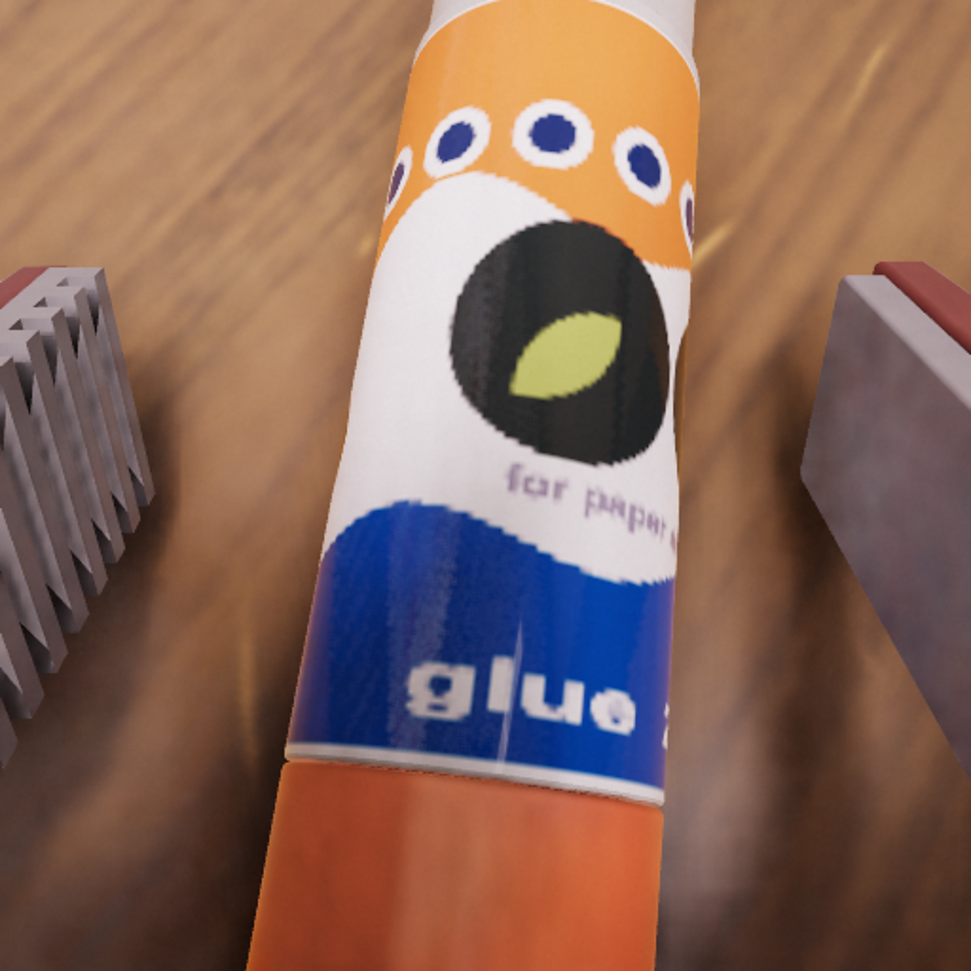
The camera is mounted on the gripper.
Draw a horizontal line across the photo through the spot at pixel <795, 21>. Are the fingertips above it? no
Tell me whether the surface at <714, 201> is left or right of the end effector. right
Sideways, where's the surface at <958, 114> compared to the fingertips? right 54 millimeters
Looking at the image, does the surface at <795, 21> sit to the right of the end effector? yes
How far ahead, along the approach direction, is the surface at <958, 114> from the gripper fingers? about 41 millimeters
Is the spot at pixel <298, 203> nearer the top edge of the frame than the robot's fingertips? yes
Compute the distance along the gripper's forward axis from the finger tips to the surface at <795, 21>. about 52 millimeters
